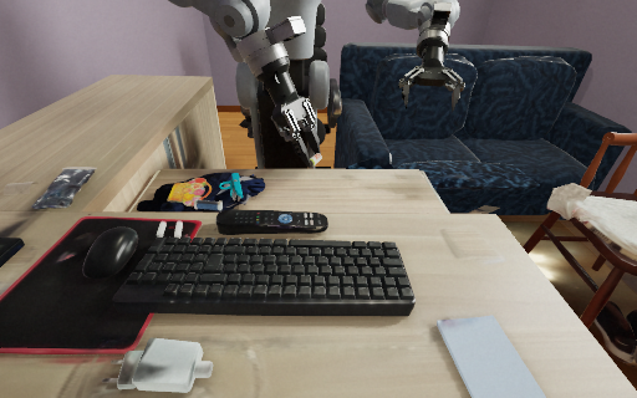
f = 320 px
I'd like the distance from the camera to the white charger plug at (158, 366).
approximately 0.328 meters
Distance of the pale flat rectangle at (478, 362) from the lens?
approximately 0.362 meters
Does the black keyboard at (203, 291) lie farther from the camera than the white crumpled covering at (606, 215)?
nope
What is the Euclidean distance between the surface at (110, 347) and the pale flat rectangle at (478, 362)?
approximately 0.423 meters
